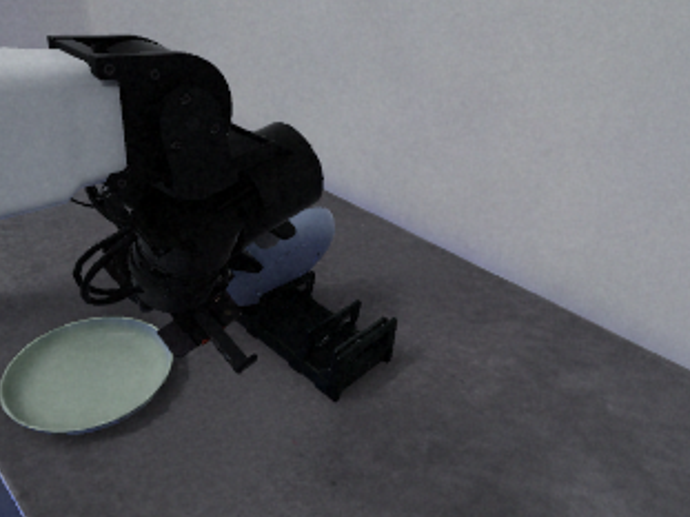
How much further from the lens than point (169, 427) is the black plate rack @ (298, 327)? 15.6 cm.
How much further from the lens than point (89, 442) is point (116, 362)? 10.2 cm.
How much further from the lens than point (435, 351) is point (85, 23)? 95.3 cm.
How much further from the lens than point (234, 347) is the green plate @ (96, 387)? 26.8 cm.
What's the camera's distance to point (143, 163)? 24.0 cm.
what's the real distance the black plate rack @ (298, 327) to point (435, 351) 20.9 cm.
If I drew a straight line from the green plate @ (96, 387) to point (85, 23), how long would it be? 152.4 cm.
